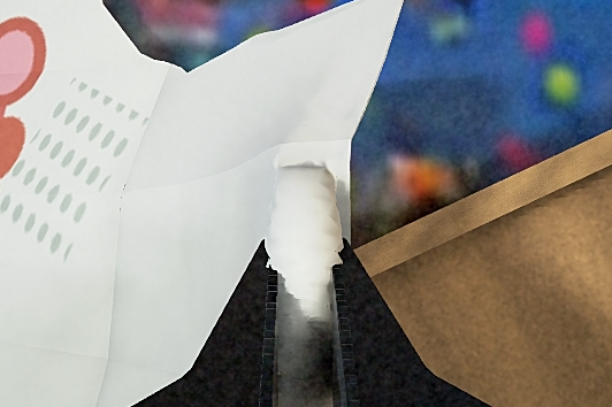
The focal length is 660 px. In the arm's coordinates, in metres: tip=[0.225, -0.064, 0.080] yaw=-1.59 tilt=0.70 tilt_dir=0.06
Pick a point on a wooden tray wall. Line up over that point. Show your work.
Wooden tray wall: pixel (593, 159)
Going straight down, the gripper lands at: (321, 250)
Gap right in the image: about 0.070 m
Gap up in the image: about 0.021 m
Image right, in the arm's axes = (cos(yaw), sin(yaw)) = (cos(-1.59), sin(-1.59)) = (-0.019, -1.000)
Image up, in the arm's axes = (-sin(yaw), cos(yaw)) = (1.000, -0.019)
Move = gap right * image right + gap up * image up = 0.070 * (-0.019, -1.000) + 0.021 * (1.000, -0.019) = (0.020, -0.070) m
Goal = tip + move = (0.225, -0.064) + (0.020, -0.070) = (0.245, -0.134) m
Distance to move = sqrt(0.020^2 + (-0.070)^2) = 0.073 m
Lined up before moving (within 0.02 m)? 0.073 >= 0.02, so no
